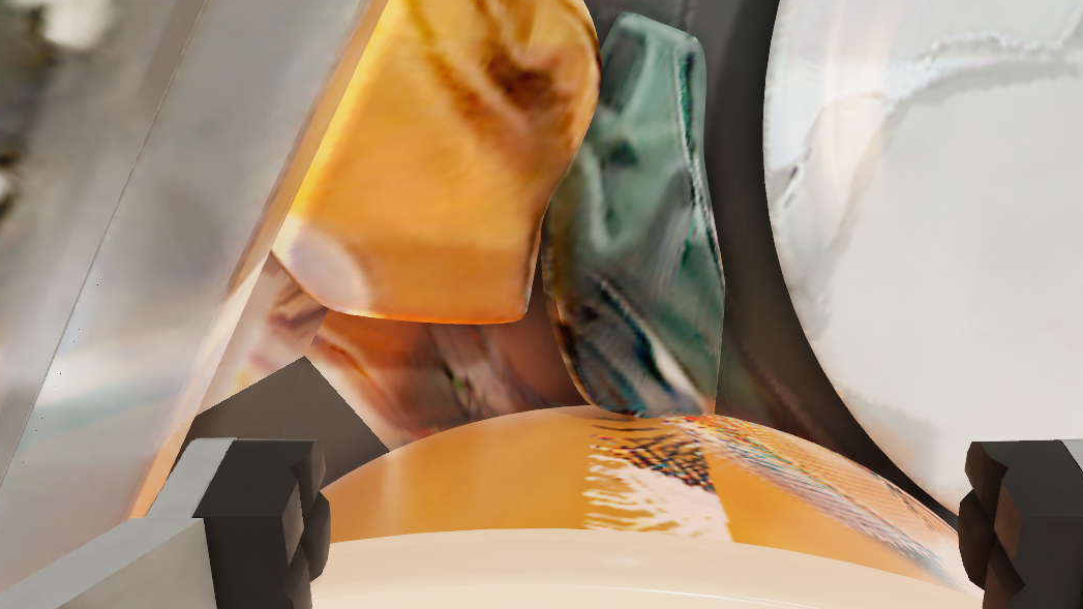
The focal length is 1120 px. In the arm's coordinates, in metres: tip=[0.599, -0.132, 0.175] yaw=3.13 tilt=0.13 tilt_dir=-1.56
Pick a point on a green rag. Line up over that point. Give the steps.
Green rag: pixel (654, 187)
Spot straight below the gripper: (622, 196)
Gap right in the image ≈ 0.008 m
Gap up in the image ≈ 0.001 m
Image right, in the arm's axes = (cos(yaw), sin(yaw)) = (cos(3.13), sin(3.13)) = (-1.000, 0.012)
Image up, in the arm's axes = (-sin(yaw), cos(yaw)) = (-0.012, -1.000)
Move = gap right * image right + gap up * image up = 0.008 * (-1.000, 0.012) + 0.001 * (-0.012, -1.000) = (-0.008, -0.001) m
New position = tip + move = (0.599, -0.132) + (-0.008, -0.001) = (0.591, -0.133) m
Distance to move = sqrt((-0.008)^2 + (-0.001)^2) = 0.008 m
Lined up already (within 0.02 m)? 0.008 < 0.02, so yes
